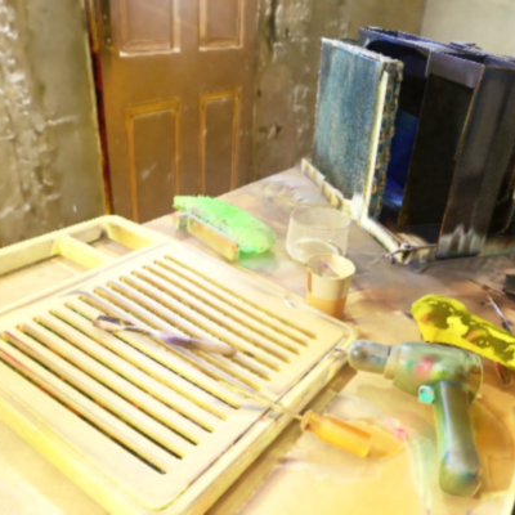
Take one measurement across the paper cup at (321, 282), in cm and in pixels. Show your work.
Real size ≈ 6.5 cm
Edge pixels: (306, 278), (348, 290)
Size in the image = √((348 - 306)² + (290 - 278)²) = 44 px
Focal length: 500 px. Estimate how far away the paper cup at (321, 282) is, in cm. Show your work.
Depth = focal length × real size / size in the image = 500 × 6.5 / 44 = 73.9 cm
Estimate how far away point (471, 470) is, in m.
0.496
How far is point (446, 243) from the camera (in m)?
0.975
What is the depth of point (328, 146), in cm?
120.2
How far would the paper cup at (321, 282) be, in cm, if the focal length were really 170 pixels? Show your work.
Depth = focal length × real size / size in the image = 170 × 6.5 / 44 = 25.1 cm
